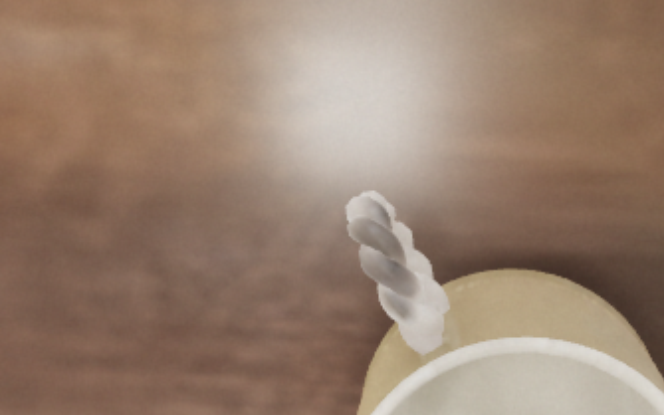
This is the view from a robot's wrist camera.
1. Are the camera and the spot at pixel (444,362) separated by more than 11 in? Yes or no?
No.
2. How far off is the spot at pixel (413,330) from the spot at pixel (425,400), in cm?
8.0 cm.
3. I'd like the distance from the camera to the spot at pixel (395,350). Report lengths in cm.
20.6 cm.
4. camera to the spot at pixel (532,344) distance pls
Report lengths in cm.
16.3 cm.
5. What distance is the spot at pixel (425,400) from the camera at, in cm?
24.9 cm.
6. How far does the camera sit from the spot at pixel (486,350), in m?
0.165 m.
